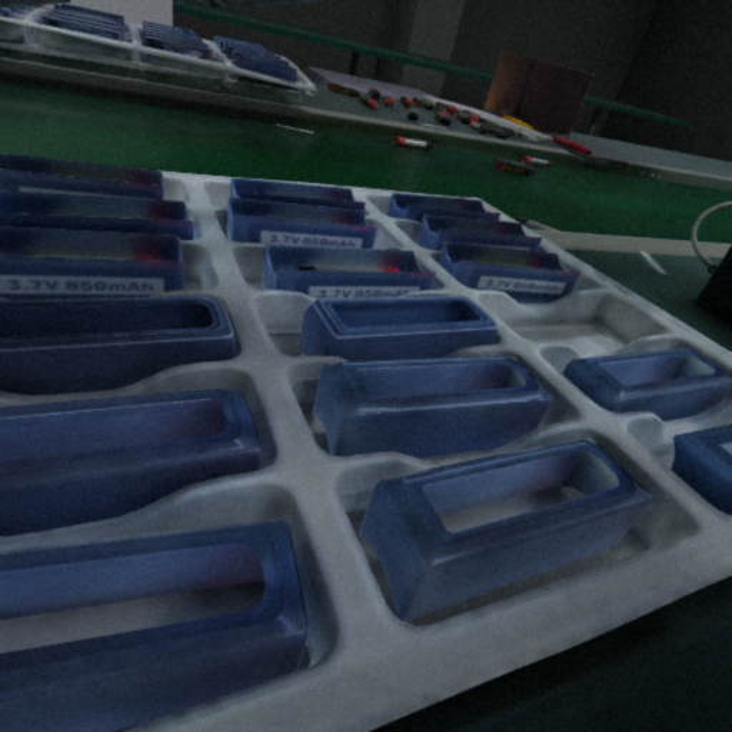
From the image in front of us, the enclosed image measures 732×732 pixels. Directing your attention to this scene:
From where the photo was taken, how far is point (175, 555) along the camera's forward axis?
0.104 m

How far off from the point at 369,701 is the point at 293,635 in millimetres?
17

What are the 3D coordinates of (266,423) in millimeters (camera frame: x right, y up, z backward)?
(-28, -17, -141)

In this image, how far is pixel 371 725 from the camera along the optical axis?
0.085 meters

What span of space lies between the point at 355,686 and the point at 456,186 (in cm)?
62.0

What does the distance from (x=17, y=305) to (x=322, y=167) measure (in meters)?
0.466

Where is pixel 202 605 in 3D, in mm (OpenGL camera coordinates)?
(-38, -55, -113)

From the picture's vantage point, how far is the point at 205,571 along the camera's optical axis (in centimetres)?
11.0

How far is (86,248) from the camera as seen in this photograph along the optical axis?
201 millimetres

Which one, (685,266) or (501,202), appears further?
(501,202)

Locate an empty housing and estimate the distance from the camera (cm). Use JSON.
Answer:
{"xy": [411, 545], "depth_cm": 11.2}

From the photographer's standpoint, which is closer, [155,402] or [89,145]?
[155,402]

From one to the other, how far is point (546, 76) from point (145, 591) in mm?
1219

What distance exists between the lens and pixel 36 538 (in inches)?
4.28

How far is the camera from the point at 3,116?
1.556 ft

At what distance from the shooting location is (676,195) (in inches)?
37.16

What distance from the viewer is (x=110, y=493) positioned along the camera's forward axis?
0.114m

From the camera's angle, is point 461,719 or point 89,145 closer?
point 461,719
